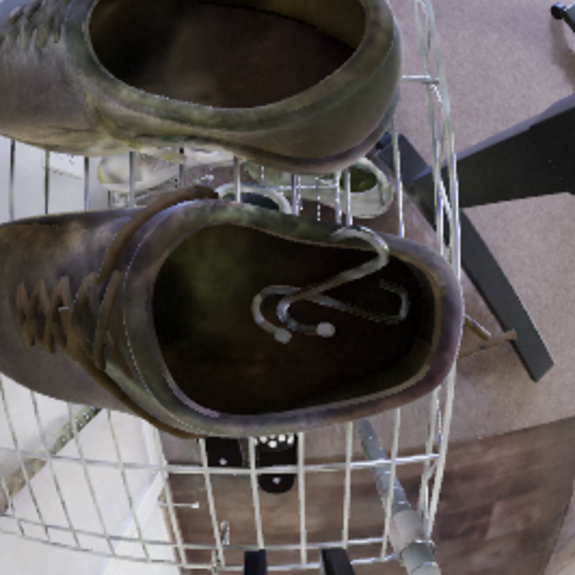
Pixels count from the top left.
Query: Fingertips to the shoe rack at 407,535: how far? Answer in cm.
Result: 18.7
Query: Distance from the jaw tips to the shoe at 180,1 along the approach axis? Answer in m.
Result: 0.019
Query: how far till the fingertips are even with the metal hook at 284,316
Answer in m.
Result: 0.059
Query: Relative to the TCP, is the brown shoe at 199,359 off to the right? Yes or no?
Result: No
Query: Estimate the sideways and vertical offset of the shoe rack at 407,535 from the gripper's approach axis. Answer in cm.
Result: right by 9.2, then down by 6.7
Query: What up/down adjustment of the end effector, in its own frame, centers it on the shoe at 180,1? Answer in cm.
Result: up by 24.7
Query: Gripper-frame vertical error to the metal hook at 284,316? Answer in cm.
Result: up by 8.7
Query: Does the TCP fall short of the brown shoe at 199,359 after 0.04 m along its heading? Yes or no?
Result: Yes
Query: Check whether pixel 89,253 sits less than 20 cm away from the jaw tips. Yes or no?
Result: Yes
